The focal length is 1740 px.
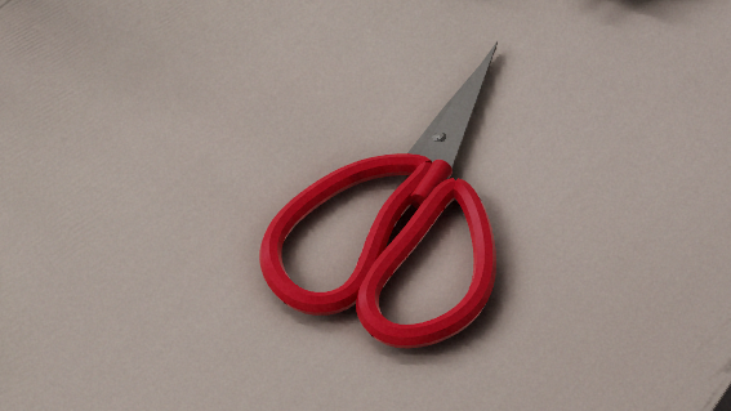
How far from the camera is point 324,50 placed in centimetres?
72.2

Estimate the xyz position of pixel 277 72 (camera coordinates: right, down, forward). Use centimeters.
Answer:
(-3.6, -5.5, 71.5)

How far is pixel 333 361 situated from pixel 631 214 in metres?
0.126

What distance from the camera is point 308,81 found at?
27.92 inches

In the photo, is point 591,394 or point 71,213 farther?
point 71,213

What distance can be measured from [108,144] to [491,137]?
0.152 metres

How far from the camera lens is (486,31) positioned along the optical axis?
723 mm

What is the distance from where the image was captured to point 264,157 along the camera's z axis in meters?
0.680

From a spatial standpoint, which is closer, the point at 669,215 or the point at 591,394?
the point at 591,394

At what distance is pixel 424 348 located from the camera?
60.6 centimetres

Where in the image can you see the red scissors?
(428,172)

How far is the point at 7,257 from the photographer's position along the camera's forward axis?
65.3 cm

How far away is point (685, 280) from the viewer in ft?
2.032

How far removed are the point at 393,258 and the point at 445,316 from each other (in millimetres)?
34

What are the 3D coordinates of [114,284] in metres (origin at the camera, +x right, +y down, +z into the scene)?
(-0.092, 0.029, 0.639)

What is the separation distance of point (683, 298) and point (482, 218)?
7.8 centimetres

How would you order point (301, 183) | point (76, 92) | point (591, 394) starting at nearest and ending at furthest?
point (591, 394), point (301, 183), point (76, 92)

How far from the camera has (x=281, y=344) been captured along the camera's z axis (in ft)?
2.010
